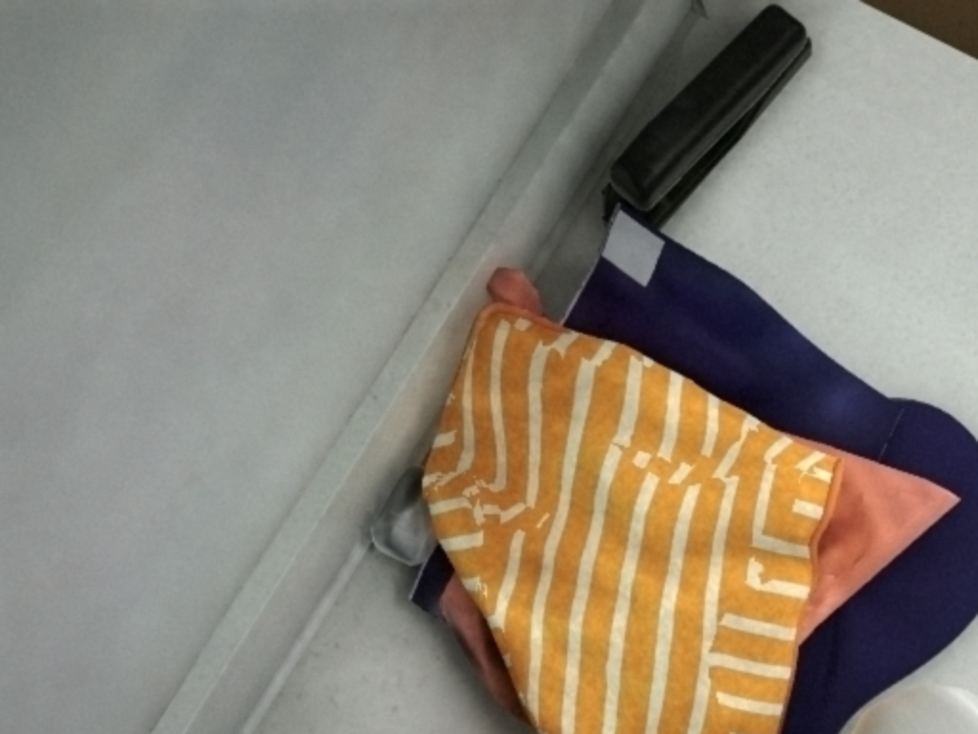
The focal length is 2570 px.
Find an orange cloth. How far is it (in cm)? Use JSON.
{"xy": [700, 526], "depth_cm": 128.4}
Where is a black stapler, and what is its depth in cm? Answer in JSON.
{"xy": [744, 83], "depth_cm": 140.7}
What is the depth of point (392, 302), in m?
1.267
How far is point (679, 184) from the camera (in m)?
1.428
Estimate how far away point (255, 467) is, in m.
1.194
